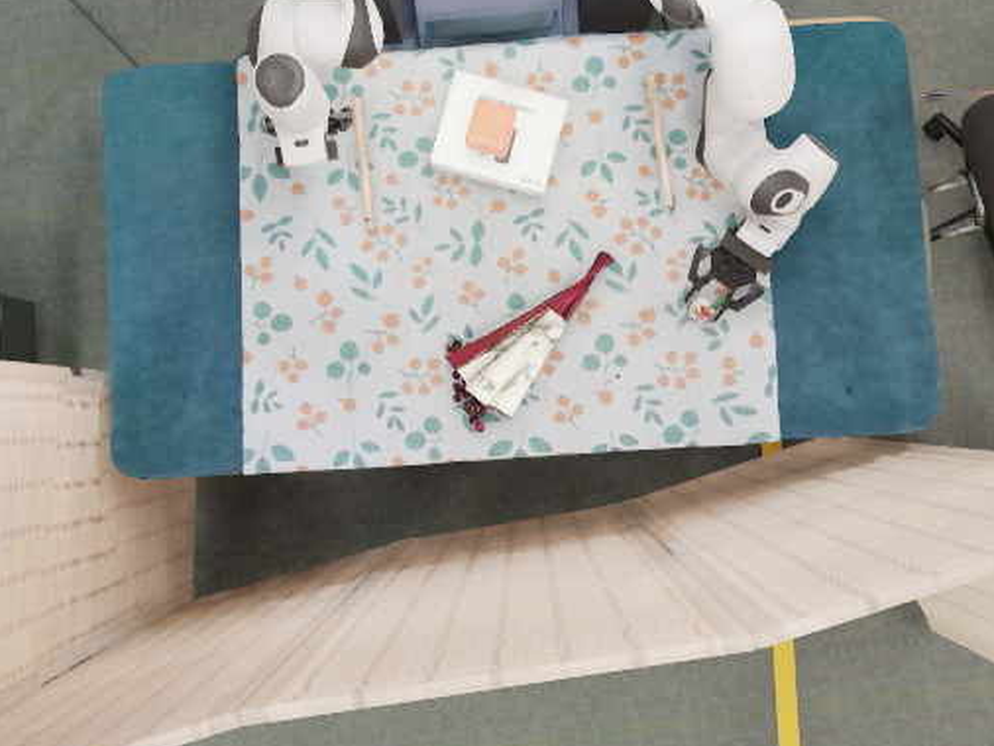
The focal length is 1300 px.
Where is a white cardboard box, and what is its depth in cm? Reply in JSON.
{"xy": [535, 130], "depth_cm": 220.5}
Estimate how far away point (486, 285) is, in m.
2.233
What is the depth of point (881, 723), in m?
2.897
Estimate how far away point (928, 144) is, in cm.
299.3
